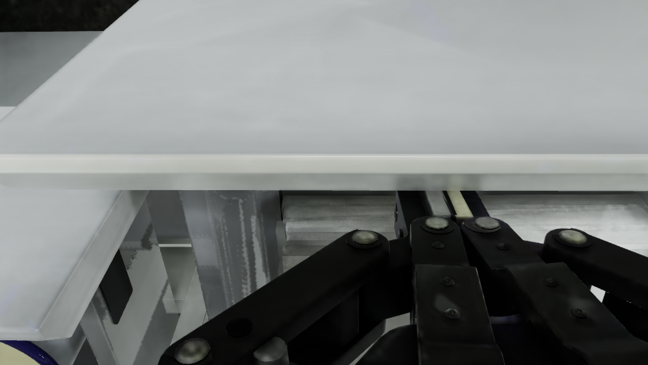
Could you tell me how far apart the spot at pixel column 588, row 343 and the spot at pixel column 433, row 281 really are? 2.7 centimetres
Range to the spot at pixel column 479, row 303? 8.8 centimetres
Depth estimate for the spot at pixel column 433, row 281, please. 9.4 centimetres
